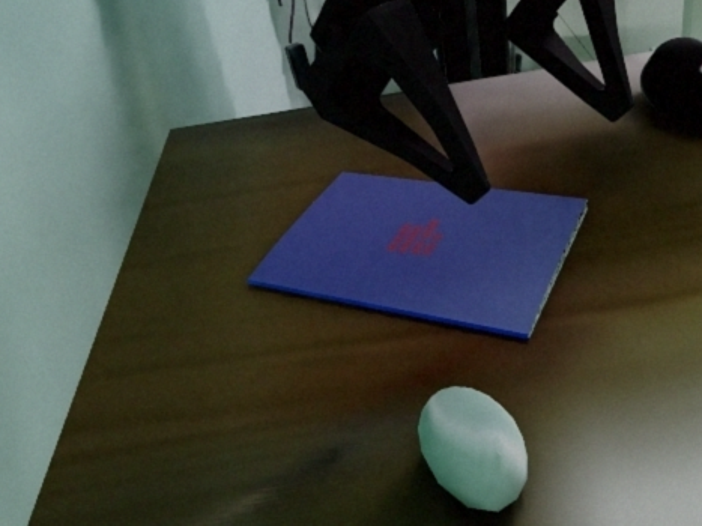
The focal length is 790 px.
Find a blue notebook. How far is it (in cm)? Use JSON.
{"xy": [427, 247], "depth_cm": 56.6}
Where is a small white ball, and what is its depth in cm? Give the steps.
Position in the image: (489, 447)
Endpoints: (427, 401), (519, 494)
Size in the image = sqrt((519 - 427)^2 + (494 - 401)^2) = 131 px
Actual size ≈ 6.2 cm
Depth = focal length * actual size / size in the image = 790 * 6.2 / 131 = 37.4 cm
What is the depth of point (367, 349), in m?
0.499
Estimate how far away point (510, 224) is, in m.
0.575
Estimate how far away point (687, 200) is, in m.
0.586
